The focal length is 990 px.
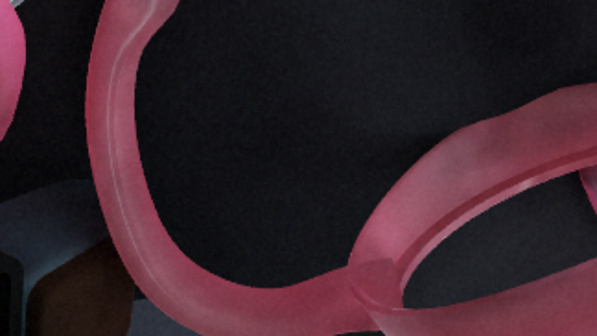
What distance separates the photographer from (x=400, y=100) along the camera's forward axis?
6.14 inches

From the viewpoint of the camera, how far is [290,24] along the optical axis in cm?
14.3

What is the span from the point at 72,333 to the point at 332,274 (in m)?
0.035

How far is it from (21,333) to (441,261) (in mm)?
85

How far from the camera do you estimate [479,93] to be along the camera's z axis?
0.518ft

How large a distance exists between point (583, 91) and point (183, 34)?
65mm

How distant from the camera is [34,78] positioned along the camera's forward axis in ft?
0.464

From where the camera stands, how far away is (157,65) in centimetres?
14.3

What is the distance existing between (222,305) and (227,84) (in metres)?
0.035

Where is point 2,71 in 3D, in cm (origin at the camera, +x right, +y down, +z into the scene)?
(-3.1, -1.0, 10.7)

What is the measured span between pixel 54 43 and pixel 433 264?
0.083 metres

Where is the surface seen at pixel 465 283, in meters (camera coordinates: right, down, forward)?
(0.033, 0.023, 0.191)

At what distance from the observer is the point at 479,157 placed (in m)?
0.162

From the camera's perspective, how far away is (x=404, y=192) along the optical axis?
156 millimetres

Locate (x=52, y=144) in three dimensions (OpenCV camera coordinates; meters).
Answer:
(-0.036, -0.003, 0.150)

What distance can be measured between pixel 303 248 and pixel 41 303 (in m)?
0.061

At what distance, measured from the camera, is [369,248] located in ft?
0.479

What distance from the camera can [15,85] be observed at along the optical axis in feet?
0.364
